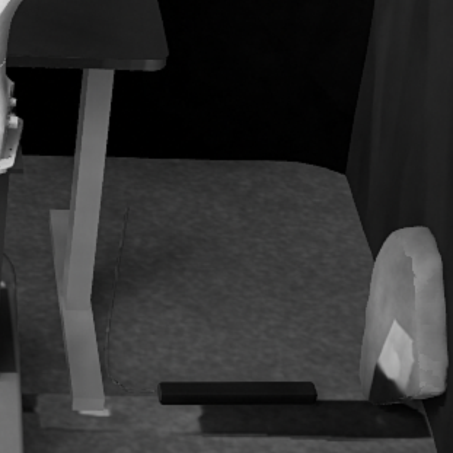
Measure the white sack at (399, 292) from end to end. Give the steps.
True size ≈ 33.5 cm
Edge pixels: (397, 230), (405, 401)
Size in the image = √((405 − 397)² + (401 − 230)²) = 171 px
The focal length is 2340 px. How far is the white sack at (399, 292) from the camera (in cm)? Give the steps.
Distance = focal length × true size ÷ size in the image = 2340 × 33.5 ÷ 171 = 458.4 cm
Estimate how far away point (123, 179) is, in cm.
533.6
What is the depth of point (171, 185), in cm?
532.6
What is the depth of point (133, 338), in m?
4.823
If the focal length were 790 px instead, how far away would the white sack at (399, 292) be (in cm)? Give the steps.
Distance = focal length × true size ÷ size in the image = 790 × 33.5 ÷ 171 = 154.8 cm
